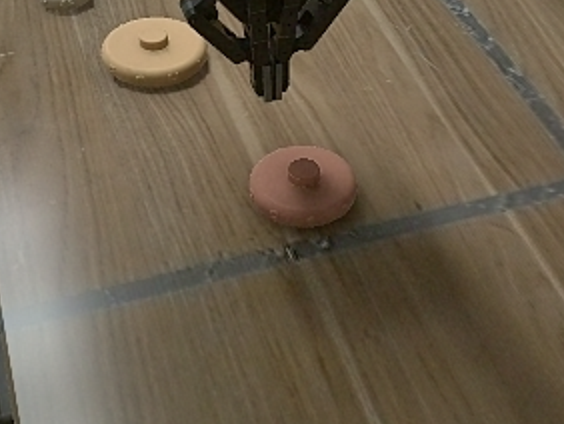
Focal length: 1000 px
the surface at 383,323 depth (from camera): 0.71 metres
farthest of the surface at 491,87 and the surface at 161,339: the surface at 491,87
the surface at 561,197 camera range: 0.81 metres
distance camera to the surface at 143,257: 0.76 metres
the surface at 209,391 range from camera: 0.67 metres
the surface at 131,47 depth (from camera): 0.92 metres
